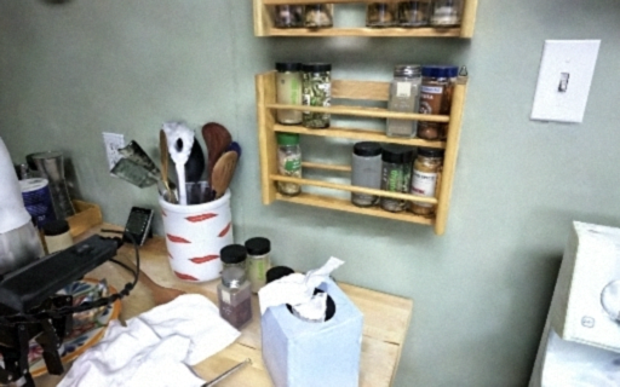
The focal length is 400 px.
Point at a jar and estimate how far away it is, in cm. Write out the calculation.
Location: (315, 81)
Edges: (301, 89), (330, 89)
Size in pixels = 330 - 301 = 29 px
Actual size: about 4.7 cm
Depth = focal length * actual size / size in pixels = 400 * 4.7 / 29 = 64.8 cm
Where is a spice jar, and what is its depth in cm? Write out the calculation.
Location: (399, 177)
Edges: (381, 175), (410, 178)
Size in pixels = sqrt((410 - 381)^2 + (178 - 175)^2) = 29 px
Actual size: about 4.6 cm
Depth = focal length * actual size / size in pixels = 400 * 4.6 / 29 = 63.4 cm
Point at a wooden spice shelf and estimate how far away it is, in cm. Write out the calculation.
Location: (265, 137)
Edges: (259, 155), (457, 150)
Size in pixels = sqrt((457 - 259)^2 + (155 - 150)^2) = 198 px
Actual size: about 32.3 cm
Depth = focal length * actual size / size in pixels = 400 * 32.3 / 198 = 65.3 cm
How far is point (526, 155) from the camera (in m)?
0.625
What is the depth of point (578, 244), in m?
0.513
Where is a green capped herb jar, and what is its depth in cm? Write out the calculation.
Location: (292, 155)
Edges: (277, 161), (301, 161)
Size in pixels = 301 - 277 = 24 px
Actual size: about 4.3 cm
Depth = focal length * actual size / size in pixels = 400 * 4.3 / 24 = 71.7 cm
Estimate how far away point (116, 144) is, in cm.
96.3
